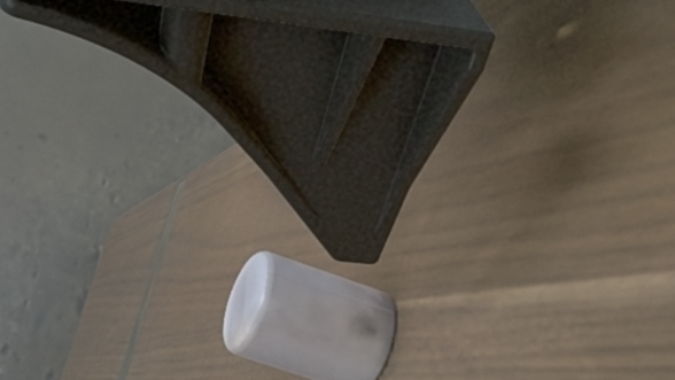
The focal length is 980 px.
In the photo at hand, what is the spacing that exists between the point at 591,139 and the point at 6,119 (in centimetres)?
67.3

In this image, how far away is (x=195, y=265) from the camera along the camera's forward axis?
54.0 cm

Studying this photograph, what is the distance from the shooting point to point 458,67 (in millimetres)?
213

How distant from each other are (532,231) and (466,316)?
0.031 metres

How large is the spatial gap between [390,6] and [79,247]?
0.674m

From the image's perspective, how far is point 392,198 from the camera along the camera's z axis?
0.809 ft

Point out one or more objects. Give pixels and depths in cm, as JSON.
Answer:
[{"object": "white bottle cap", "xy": [301, 335], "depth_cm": 29.0}]

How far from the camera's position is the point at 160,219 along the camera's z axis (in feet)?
2.184

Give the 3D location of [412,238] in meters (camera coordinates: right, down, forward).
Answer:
(0.023, 0.015, 0.315)

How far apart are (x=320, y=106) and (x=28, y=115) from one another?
0.659 m

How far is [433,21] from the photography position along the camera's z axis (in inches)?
8.02

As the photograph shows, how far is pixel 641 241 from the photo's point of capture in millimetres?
218

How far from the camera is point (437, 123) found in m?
0.223

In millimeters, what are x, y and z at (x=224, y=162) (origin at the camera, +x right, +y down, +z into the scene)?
(-65, -16, 562)

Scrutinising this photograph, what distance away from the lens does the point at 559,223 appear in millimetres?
247
